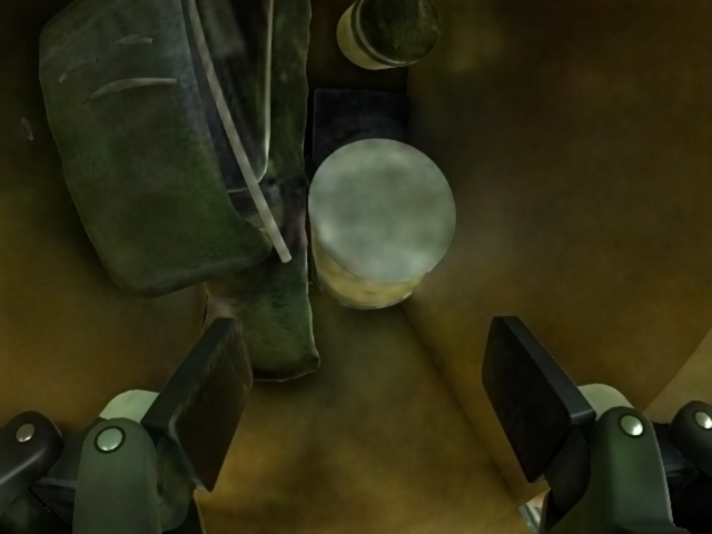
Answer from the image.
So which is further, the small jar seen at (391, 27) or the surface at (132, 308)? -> The small jar seen at (391, 27)
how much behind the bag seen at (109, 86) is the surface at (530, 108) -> ~53mm
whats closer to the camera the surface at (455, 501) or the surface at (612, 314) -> The surface at (612, 314)
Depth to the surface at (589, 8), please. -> ~54mm
